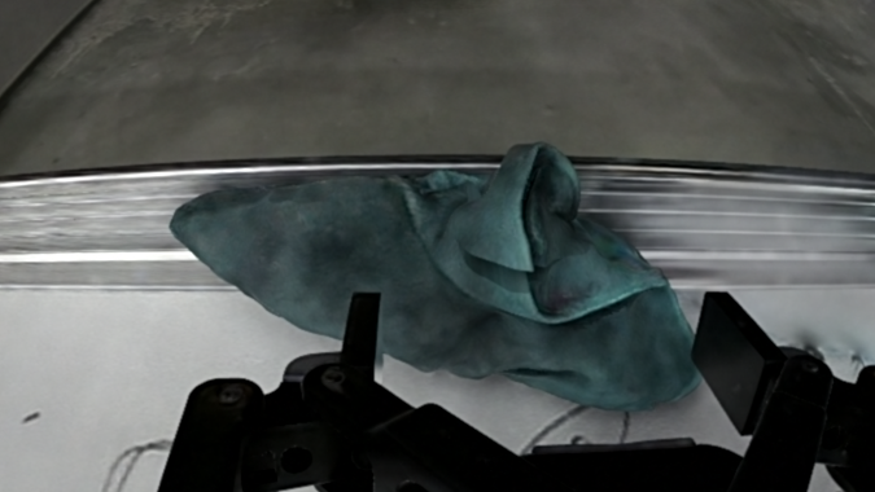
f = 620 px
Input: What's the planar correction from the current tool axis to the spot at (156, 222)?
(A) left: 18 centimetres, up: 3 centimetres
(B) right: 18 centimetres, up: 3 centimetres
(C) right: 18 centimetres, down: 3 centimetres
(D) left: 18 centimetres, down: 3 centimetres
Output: (D) left: 18 centimetres, down: 3 centimetres
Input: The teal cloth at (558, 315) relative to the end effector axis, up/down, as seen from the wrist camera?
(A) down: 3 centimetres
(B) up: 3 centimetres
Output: (A) down: 3 centimetres
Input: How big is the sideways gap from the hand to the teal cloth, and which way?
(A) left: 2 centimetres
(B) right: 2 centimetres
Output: (B) right: 2 centimetres
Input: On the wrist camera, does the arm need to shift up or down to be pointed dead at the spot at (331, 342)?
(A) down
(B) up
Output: (A) down
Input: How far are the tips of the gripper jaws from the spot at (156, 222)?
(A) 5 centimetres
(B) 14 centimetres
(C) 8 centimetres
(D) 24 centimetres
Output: (D) 24 centimetres
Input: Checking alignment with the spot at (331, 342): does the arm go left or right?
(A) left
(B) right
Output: (A) left
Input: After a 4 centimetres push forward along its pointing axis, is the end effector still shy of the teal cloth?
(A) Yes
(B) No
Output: (A) Yes
